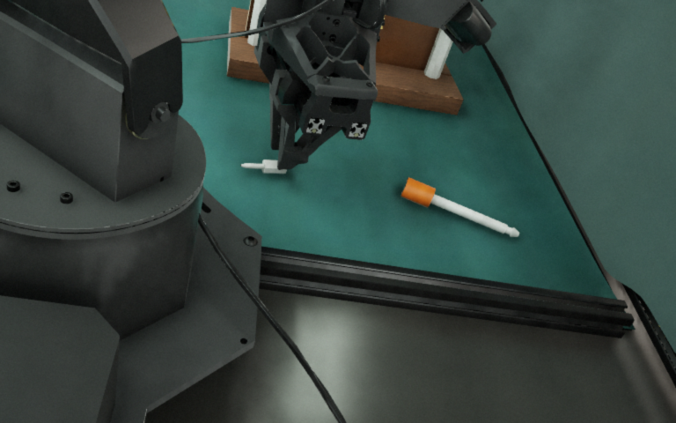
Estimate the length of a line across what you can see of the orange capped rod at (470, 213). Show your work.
Real size ≈ 10.1 cm
Edge pixels: (404, 186), (519, 234)
Apparent size = √((519 - 404)² + (234 - 186)²) = 125 px
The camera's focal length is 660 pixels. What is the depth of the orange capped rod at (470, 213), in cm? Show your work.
Distance from the camera = focal length · real size / apparent size = 660 · 10.1 / 125 = 53.3 cm
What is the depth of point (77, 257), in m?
0.28
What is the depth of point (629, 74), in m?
0.56
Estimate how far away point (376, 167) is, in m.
0.57
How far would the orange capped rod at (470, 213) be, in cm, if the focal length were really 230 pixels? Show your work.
Distance from the camera = focal length · real size / apparent size = 230 · 10.1 / 125 = 18.6 cm
